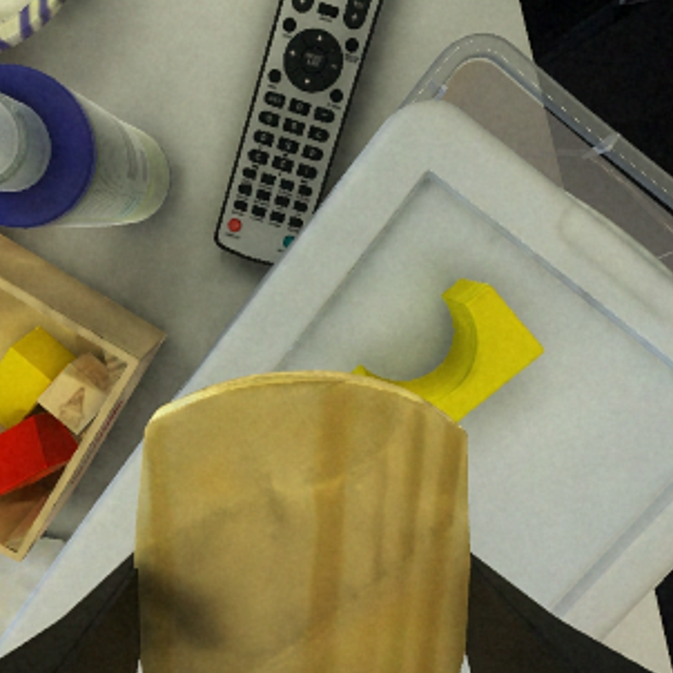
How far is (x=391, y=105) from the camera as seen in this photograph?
0.30 meters

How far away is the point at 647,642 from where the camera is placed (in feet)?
1.29

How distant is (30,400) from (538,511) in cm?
26.8

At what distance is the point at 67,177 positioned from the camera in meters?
0.16

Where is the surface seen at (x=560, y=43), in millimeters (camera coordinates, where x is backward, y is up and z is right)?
(-317, 167, 124)

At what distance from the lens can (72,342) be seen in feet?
1.00

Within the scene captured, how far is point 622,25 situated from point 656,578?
43.12 inches

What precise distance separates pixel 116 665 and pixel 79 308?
211mm

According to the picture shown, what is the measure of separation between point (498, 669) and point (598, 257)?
156 mm

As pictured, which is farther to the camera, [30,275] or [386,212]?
[30,275]

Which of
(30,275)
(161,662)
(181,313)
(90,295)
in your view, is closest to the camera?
(161,662)

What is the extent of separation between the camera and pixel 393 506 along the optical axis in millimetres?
104

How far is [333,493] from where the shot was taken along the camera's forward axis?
102mm

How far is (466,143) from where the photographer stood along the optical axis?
193mm

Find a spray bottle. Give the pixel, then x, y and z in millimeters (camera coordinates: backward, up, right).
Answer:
(56,139), at (-156, 61, -87)

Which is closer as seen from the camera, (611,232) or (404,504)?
(404,504)

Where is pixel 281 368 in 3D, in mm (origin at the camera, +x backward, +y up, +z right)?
(-211, -12, -23)

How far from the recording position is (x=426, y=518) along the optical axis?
105 mm
